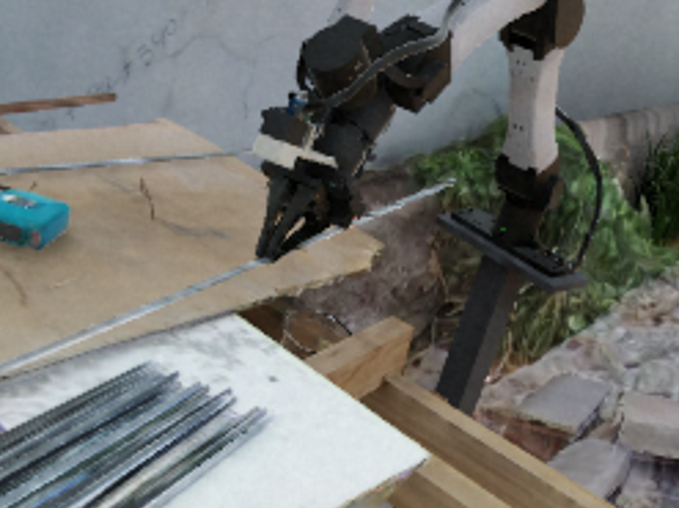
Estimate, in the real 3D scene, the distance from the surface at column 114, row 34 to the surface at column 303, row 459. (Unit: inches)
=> 59.8
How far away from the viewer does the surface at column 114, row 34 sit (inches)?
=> 78.0
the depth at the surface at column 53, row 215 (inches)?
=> 36.6
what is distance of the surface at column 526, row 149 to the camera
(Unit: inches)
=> 45.6
